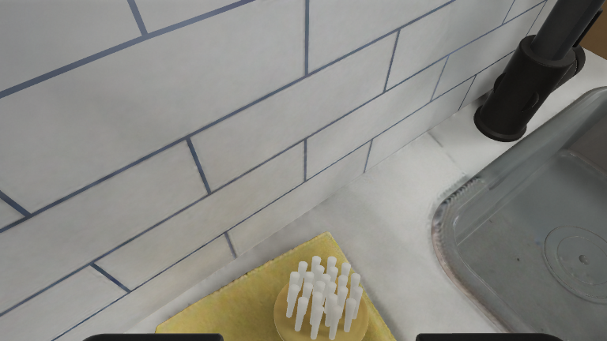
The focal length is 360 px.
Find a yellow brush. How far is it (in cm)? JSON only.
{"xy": [322, 307], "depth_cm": 13.8}
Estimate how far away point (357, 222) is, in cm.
22.5
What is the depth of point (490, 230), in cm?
29.3
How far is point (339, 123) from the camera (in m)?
0.179
